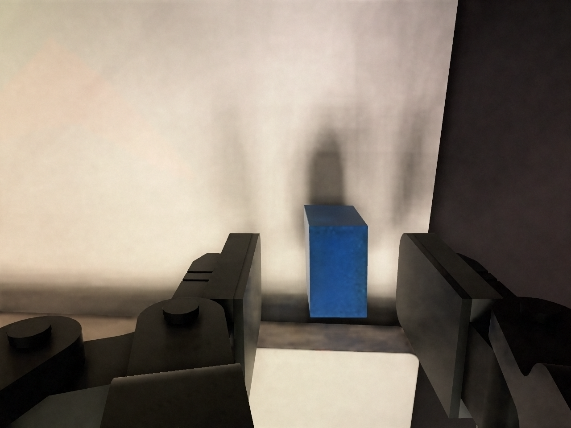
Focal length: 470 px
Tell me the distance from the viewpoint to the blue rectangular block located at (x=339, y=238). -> 0.098 m
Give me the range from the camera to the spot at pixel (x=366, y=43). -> 0.111 m
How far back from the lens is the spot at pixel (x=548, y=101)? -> 0.121 m
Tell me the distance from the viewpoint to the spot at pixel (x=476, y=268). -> 0.096 m
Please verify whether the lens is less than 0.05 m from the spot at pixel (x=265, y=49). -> no
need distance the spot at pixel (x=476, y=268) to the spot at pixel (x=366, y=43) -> 0.057 m
